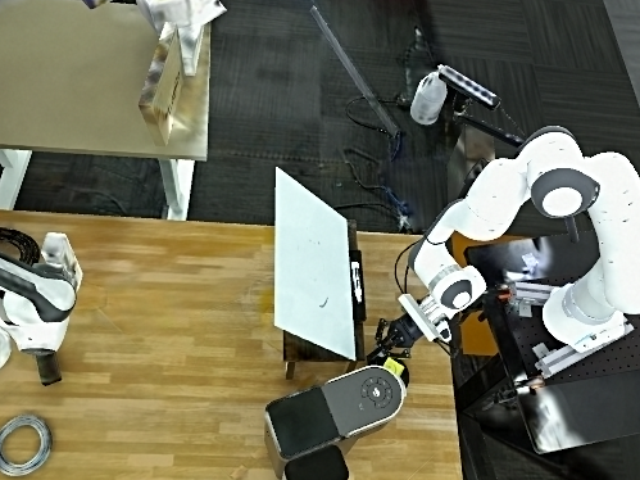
Input: Between the coffee machine at (385, 392) and the white jug at (434, 98), which is at greater depth?
Output: The white jug
Input: Say the depth of the whiteboard at (308, 231).
Output: Approx. 135 cm
Input: what depth is the point at (239, 295) at
Output: Approx. 162 cm
